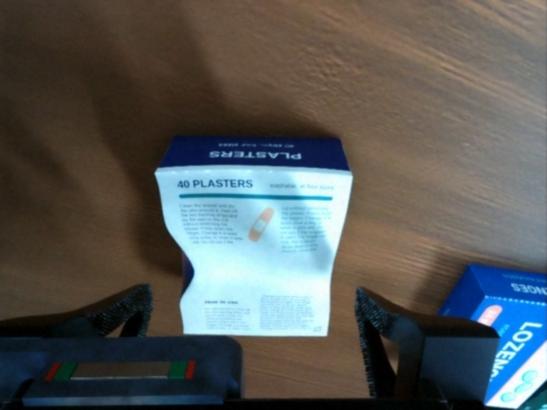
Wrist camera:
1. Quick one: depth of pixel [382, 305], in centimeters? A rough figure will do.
I'd say 15 cm.
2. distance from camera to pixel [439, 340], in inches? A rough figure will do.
About 4 in.
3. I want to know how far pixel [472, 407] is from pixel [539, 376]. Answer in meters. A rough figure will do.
Straight line: 0.21 m.
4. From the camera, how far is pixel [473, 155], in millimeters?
About 204 mm.
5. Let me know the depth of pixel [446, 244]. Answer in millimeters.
239 mm or so.
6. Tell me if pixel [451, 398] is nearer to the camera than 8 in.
Yep.
